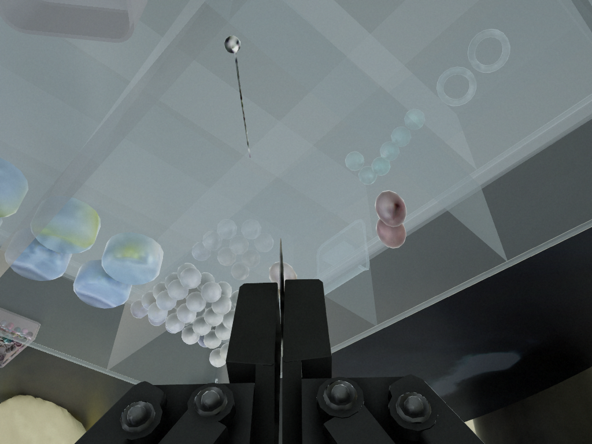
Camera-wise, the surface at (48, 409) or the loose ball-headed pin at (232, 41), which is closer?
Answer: The loose ball-headed pin at (232, 41).
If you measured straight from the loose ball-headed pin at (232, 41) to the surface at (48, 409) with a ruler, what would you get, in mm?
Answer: Roughly 387 mm.
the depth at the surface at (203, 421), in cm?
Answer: Roughly 7.1 cm.
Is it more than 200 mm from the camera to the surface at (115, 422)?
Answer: No.
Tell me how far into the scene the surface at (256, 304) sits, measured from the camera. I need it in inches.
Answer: Roughly 3.7 in.
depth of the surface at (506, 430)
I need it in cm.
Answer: Roughly 44.4 cm.
